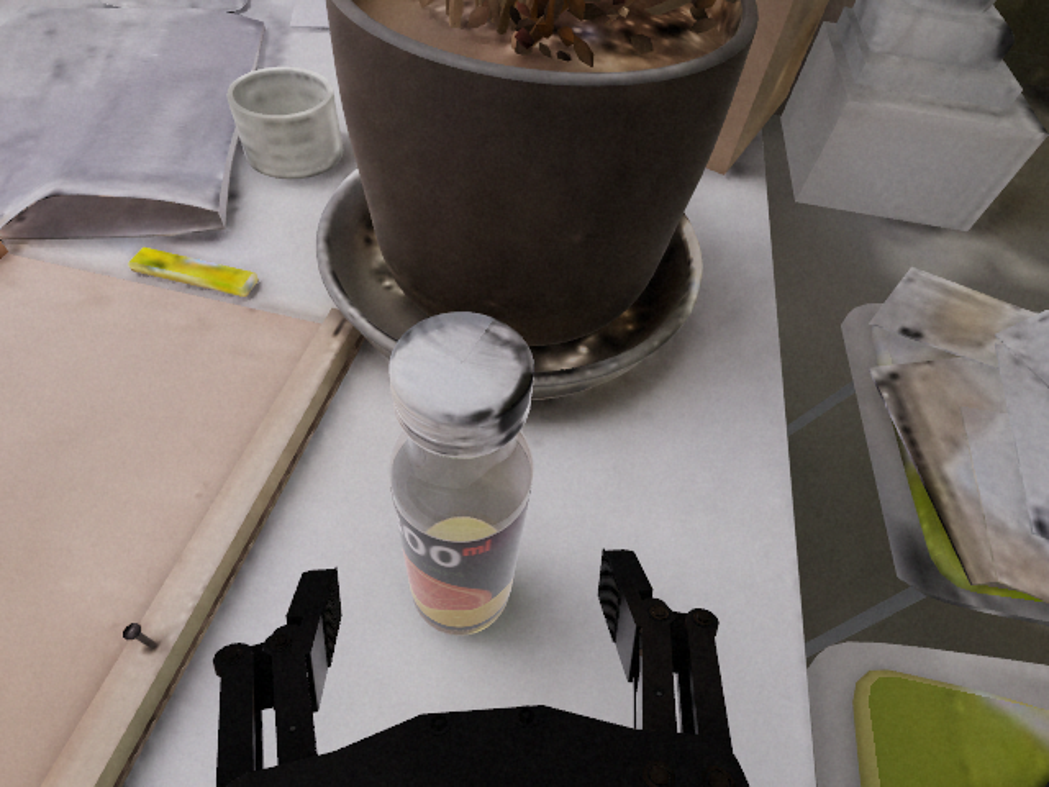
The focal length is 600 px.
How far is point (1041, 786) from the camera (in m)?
0.534
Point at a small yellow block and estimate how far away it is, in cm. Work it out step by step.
Location: (148, 266)
Edges: (132, 257), (253, 285)
Size in the image = √((253 - 132)² + (285 - 257)²) = 124 px
Real size ≈ 9.1 cm
Distance = focal length · real size / size in the image = 600 · 9.1 / 124 = 44.0 cm
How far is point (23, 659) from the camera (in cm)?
28.3
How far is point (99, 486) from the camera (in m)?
0.337
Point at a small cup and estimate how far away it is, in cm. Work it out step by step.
Location: (297, 131)
Edges: (274, 67), (297, 178)
Size in the image = √((297 - 274)² + (178 - 67)²) = 113 px
Real size ≈ 10.0 cm
Distance = focal length · real size / size in the image = 600 · 10.0 / 113 = 53.1 cm
